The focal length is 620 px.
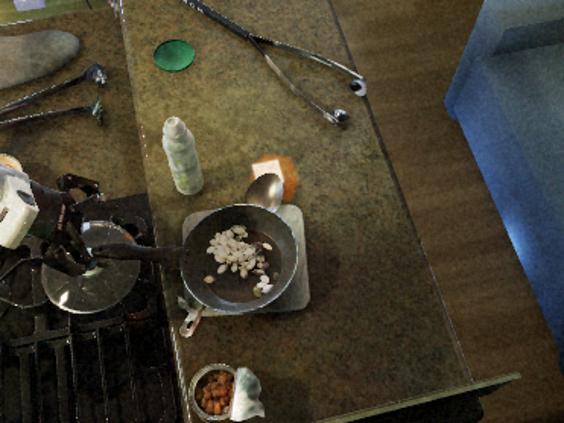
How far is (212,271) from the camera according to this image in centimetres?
107.9

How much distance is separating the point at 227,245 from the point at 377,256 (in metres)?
0.269

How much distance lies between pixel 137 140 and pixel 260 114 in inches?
13.21

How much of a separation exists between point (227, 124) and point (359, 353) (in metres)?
0.520

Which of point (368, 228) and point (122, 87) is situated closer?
point (368, 228)

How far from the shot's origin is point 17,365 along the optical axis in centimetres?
118.6

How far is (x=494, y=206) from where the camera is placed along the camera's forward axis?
2.386 metres

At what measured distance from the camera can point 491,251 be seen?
2300 millimetres

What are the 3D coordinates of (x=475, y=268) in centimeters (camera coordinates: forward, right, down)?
(226.9, 71.0, 21.0)

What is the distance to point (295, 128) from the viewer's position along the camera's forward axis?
1233 mm

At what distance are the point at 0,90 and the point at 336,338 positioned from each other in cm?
100.2

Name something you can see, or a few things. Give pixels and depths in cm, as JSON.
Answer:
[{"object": "black pan", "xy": [196, 267], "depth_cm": 107.9}, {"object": "grey oven mitt", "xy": [20, 52], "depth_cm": 148.3}]

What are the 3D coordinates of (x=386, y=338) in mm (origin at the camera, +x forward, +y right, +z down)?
(1039, 176, 213)

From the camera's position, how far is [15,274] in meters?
1.268

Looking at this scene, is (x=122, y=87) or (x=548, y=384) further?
(x=548, y=384)

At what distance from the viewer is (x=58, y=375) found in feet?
3.780

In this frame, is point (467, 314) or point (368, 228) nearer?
point (368, 228)

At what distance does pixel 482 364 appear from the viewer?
6.931 feet
